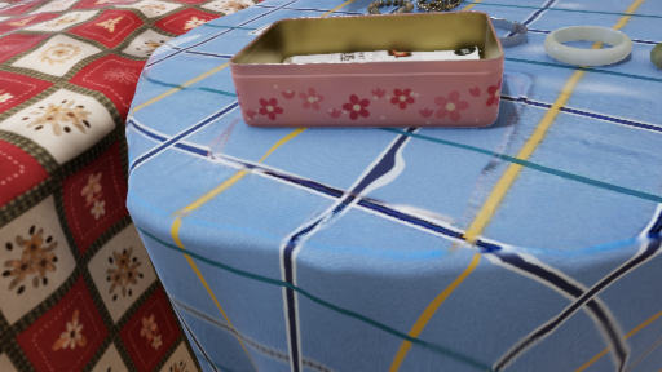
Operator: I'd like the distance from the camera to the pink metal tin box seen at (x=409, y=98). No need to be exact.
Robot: 34 centimeters.
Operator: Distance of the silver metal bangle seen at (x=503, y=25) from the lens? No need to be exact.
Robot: 50 centimeters.
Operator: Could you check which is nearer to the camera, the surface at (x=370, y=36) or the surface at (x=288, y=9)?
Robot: The surface at (x=370, y=36).
